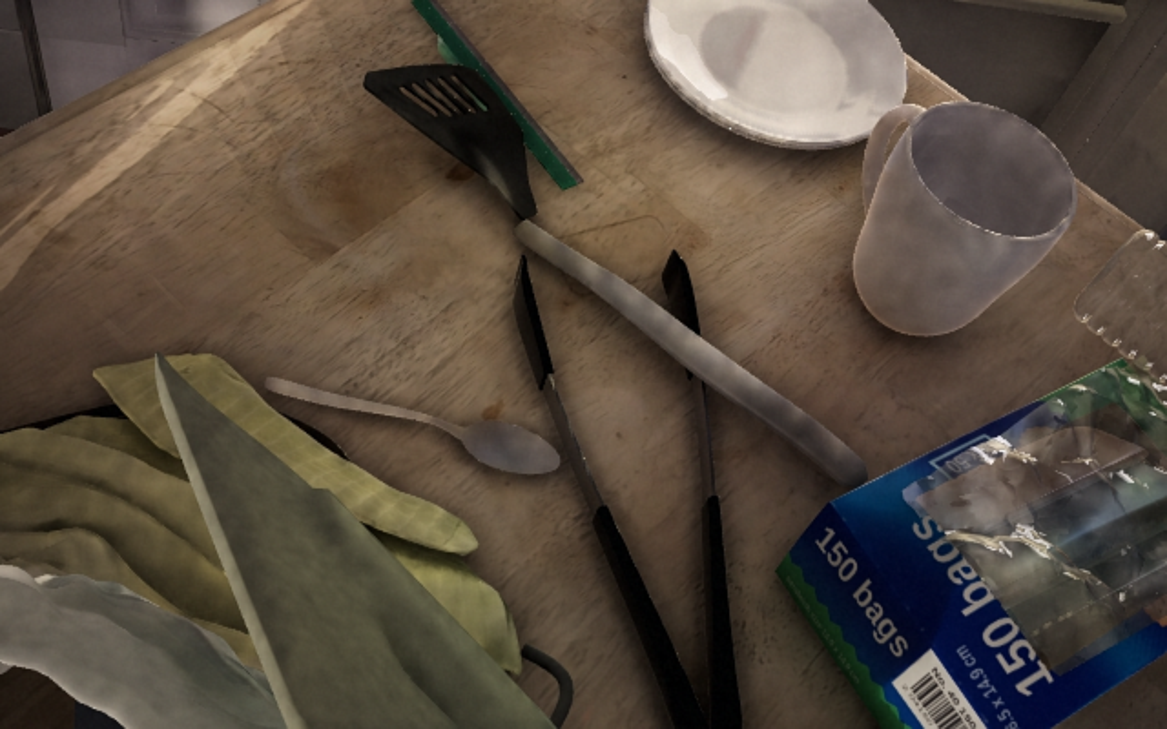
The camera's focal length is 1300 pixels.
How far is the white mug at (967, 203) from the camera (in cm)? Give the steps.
True size: about 12.1 cm
Endpoints: (955, 329), (978, 102)
Size in the image = sqrt((978 - 955)^2 + (329 - 102)^2) = 228 px
Distance from the camera = focal length * true size / size in the image = 1300 * 12.1 / 228 = 69.0 cm
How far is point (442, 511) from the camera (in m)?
0.59
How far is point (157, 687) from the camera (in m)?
0.30
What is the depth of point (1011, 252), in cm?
63.9
